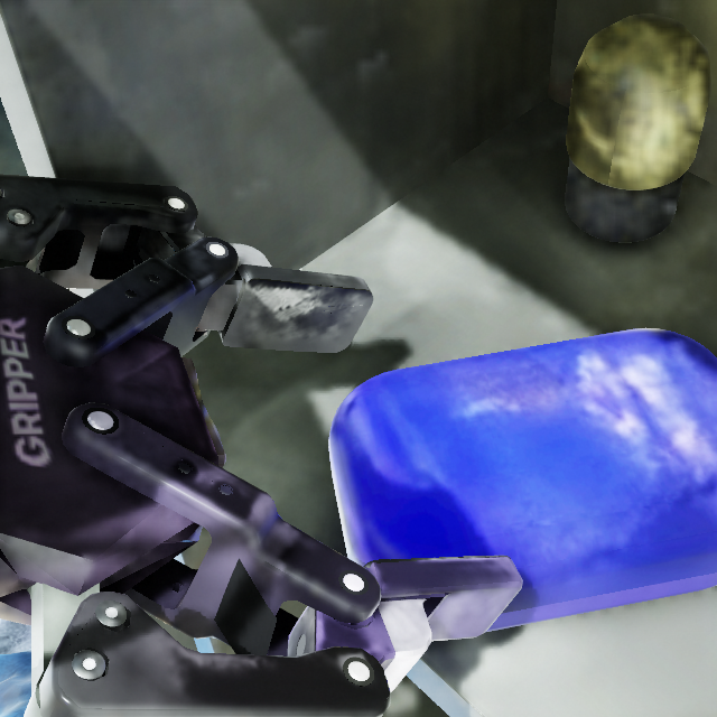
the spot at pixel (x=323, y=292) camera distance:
11.1 inches
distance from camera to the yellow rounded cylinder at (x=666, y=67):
12.5 inches
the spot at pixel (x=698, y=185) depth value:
15.2 inches
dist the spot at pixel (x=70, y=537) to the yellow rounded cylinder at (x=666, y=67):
8.7 inches
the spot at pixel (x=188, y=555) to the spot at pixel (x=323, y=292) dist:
6.8 inches
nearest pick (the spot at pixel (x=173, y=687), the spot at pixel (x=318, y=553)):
The spot at pixel (x=173, y=687)
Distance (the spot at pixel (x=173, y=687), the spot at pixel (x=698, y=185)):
11.1 inches
